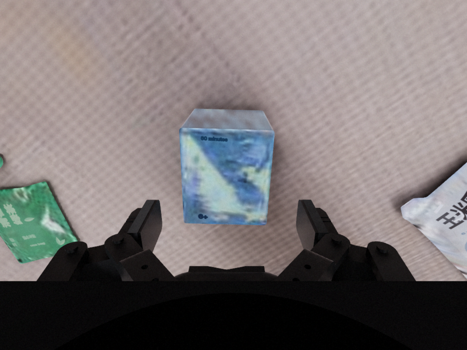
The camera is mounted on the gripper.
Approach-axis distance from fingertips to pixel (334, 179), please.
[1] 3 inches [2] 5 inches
[2] 5 inches

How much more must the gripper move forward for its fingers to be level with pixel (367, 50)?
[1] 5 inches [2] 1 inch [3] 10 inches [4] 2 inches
[1] 5 inches

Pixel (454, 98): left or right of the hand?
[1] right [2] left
[1] right

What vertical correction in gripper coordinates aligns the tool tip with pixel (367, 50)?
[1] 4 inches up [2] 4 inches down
[1] 4 inches up

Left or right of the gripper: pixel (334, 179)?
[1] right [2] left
[1] right

